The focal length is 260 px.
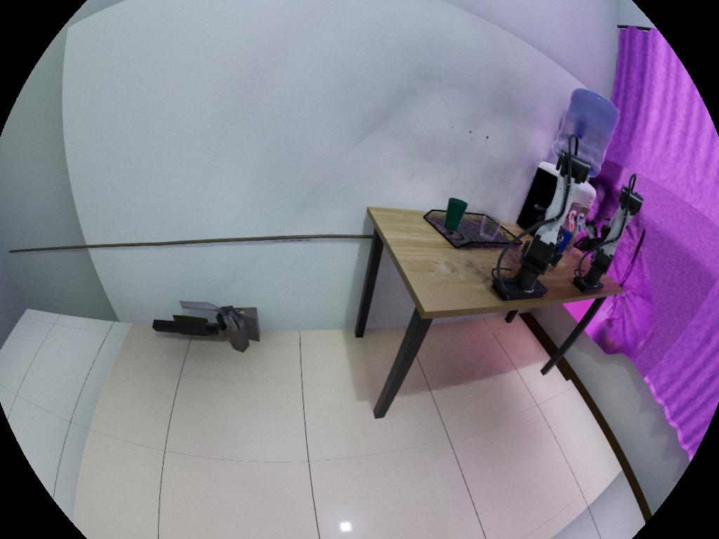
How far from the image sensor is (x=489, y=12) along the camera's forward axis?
1.978 feet

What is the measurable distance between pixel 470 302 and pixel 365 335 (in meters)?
0.881

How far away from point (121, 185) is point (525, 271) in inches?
58.28

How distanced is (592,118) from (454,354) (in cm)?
138.8

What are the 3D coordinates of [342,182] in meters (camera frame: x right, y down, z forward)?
(-0.063, -0.329, 0.965)

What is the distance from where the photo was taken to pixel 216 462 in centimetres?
71.2

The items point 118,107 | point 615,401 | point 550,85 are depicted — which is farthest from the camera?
point 615,401

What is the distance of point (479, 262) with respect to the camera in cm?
78.9

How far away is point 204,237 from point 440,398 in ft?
4.225

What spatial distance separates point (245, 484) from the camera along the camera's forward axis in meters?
0.674

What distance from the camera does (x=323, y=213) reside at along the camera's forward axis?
1.021 metres

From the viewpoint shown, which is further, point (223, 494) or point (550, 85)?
point (550, 85)

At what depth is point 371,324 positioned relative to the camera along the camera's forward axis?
144.4cm

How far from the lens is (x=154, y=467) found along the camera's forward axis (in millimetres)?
595

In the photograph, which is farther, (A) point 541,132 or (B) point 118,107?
(A) point 541,132

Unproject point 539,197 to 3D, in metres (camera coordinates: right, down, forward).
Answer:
(0.859, -0.343, 1.024)

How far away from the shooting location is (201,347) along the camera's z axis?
114.1 cm
